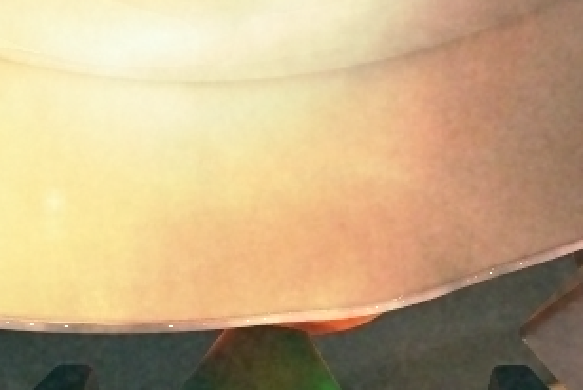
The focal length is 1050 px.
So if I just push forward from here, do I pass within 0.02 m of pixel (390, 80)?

Nope.

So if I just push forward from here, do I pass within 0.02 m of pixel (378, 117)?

Nope.

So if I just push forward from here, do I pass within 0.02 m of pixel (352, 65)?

Nope.

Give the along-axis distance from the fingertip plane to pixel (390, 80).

About 0.9 cm.

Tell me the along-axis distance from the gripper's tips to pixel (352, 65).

About 1.0 cm.

